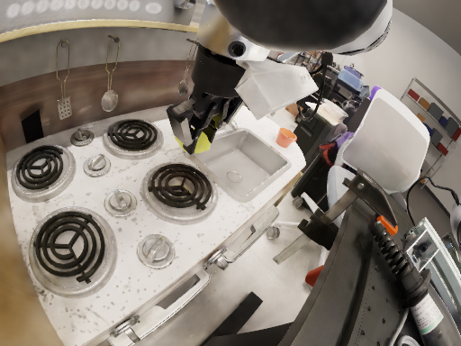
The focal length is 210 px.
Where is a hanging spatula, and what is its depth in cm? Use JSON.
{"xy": [59, 111], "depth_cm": 26.1}
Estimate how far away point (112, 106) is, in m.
0.35
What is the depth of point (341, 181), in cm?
79.7
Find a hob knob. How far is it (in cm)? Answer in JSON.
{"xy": [122, 203], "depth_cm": 26.7}
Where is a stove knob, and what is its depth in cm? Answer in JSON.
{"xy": [158, 249], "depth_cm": 24.1}
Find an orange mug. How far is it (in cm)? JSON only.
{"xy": [284, 137], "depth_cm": 57.1}
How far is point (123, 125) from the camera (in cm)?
39.2
